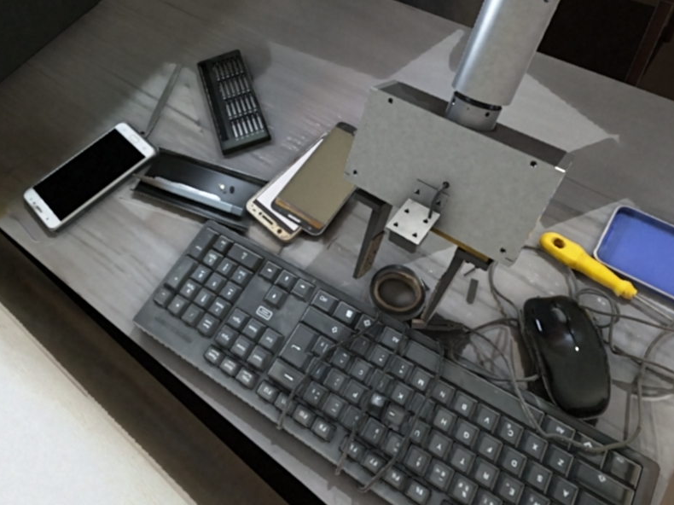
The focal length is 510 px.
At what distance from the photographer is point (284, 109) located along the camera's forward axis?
2.036 ft

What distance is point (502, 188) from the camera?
37.0cm

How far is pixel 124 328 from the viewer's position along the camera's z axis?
518mm

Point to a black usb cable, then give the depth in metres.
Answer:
(442, 323), 0.484 metres

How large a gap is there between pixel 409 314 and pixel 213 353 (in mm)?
183

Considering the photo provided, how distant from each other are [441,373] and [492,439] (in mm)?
60

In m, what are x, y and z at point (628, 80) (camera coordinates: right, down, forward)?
(0.689, -0.415, 1.256)

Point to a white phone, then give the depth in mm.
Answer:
(119, 143), 603 mm

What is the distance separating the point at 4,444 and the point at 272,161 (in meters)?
0.376

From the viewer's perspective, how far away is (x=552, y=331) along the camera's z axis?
457mm

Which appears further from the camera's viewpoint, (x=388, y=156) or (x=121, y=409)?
(x=121, y=409)

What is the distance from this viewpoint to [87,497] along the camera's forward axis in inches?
13.83

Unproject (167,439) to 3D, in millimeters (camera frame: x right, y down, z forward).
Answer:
(-237, 255, 728)

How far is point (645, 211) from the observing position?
53.2cm

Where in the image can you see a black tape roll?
(415, 281)

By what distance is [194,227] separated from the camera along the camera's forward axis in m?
0.560

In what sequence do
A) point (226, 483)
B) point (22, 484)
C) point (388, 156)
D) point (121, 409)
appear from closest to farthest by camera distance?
point (22, 484), point (388, 156), point (121, 409), point (226, 483)

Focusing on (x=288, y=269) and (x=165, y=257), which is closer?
(x=288, y=269)

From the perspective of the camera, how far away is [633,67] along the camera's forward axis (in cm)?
122.5

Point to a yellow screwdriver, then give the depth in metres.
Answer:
(569, 248), 0.506 metres

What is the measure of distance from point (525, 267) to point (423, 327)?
4.58 inches

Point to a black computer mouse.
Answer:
(551,322)

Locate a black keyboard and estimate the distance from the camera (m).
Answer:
(345,358), 0.466 m
